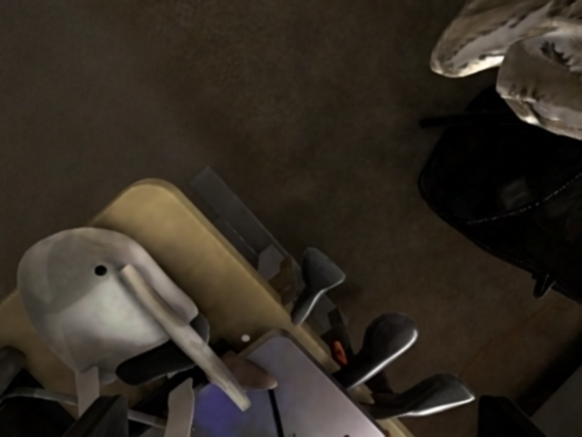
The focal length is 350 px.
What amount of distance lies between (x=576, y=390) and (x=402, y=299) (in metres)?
0.593

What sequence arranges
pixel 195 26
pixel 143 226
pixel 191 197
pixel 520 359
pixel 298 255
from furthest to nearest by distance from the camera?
pixel 520 359 > pixel 298 255 > pixel 191 197 > pixel 195 26 > pixel 143 226

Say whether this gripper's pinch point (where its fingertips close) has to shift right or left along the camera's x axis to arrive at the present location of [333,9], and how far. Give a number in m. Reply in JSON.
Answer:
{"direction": "right", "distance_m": 0.110}

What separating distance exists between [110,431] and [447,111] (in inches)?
43.96

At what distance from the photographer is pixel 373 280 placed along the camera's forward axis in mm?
1155

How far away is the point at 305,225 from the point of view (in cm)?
109.0

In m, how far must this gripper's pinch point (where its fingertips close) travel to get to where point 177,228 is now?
0.239

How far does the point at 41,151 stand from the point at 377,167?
0.985 meters

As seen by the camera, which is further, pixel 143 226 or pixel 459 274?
pixel 459 274

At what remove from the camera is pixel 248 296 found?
1.085 feet

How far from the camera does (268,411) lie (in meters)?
0.326

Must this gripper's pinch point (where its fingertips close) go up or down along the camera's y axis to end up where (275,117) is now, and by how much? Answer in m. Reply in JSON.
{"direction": "up", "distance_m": 0.341}

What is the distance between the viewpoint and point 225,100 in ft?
3.203

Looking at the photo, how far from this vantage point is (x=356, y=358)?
357mm

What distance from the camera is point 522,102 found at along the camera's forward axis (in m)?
0.369

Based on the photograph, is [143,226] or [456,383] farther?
[456,383]

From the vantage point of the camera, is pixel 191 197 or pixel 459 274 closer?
pixel 191 197

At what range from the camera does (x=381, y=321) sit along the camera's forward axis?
1.117 ft

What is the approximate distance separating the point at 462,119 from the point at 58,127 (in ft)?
3.570

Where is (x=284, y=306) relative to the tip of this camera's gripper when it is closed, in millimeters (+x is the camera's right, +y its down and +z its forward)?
(-10, 35, 244)

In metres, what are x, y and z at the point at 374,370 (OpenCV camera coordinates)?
(0.084, 0.153, 0.350)

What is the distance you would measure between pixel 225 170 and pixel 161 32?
1.313 feet

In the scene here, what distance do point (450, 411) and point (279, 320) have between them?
1329 mm

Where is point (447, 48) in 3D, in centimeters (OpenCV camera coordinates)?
(21.6, -23.3, 47.5)

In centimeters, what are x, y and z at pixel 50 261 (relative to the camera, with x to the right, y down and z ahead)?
(-17.1, 3.1, 24.6)

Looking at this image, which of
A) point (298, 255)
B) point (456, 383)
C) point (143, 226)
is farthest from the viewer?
point (298, 255)

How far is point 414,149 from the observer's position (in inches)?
40.81
